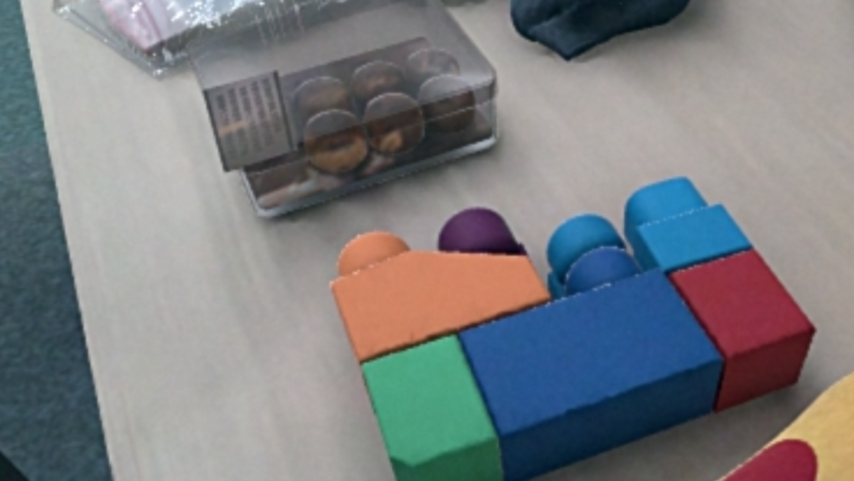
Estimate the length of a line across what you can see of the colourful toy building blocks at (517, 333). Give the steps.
Real size: about 13.2 cm
Endpoints: (364, 386), (758, 252)
Size in the image = sqrt((758 - 364)^2 + (386 - 252)^2) = 416 px
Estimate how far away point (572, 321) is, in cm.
26.2
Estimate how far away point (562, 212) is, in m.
0.339
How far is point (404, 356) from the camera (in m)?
0.255
